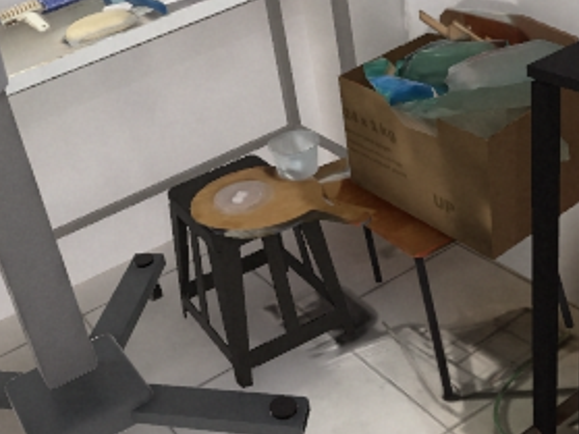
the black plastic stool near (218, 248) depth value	1.86 metres.
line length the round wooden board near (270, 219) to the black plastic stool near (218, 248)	0.13 metres.
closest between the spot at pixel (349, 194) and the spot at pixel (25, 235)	The spot at pixel (25, 235).
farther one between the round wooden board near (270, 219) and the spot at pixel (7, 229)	The round wooden board near (270, 219).
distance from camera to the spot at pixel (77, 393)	1.84 metres.
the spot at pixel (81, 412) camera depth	1.79 metres.
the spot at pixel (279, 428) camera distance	1.73 metres.
